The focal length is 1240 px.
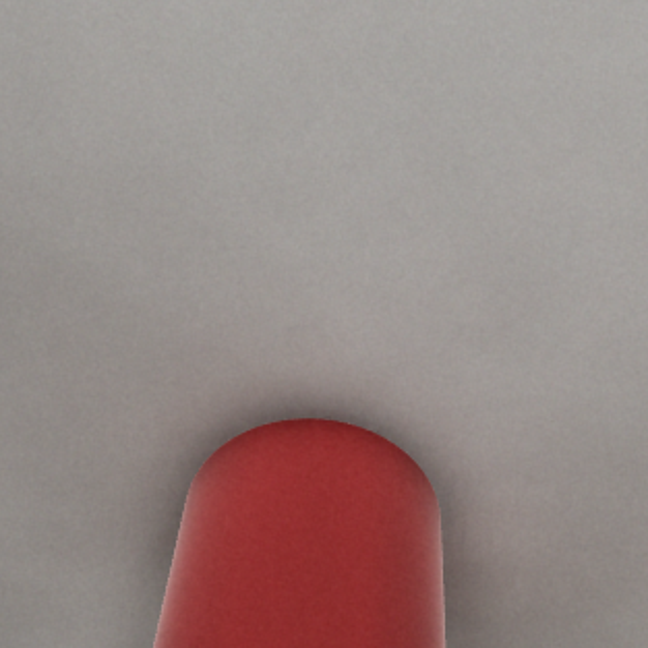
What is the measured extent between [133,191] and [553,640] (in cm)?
7.2

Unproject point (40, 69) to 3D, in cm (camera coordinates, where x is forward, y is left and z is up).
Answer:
(11.2, 2.5, 2.2)

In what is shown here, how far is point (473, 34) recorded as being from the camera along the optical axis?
108 millimetres

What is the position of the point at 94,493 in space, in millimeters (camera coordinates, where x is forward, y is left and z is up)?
(136, 25, -18)

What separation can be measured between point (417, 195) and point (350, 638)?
41mm

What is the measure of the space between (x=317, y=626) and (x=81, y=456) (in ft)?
0.135

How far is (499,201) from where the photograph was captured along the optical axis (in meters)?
0.116

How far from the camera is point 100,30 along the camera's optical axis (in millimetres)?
110

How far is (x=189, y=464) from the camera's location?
0.133 m

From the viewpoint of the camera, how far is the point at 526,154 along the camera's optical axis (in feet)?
0.371

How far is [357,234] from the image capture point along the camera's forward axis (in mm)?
118

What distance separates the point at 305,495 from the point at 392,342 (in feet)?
0.060

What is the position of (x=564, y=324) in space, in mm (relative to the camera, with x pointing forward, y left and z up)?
(122, -24, 0)

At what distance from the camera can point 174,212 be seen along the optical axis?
11.8cm

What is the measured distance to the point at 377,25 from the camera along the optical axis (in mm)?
108

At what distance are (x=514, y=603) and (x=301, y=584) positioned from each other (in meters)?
0.043

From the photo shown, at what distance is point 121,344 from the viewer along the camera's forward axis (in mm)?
126
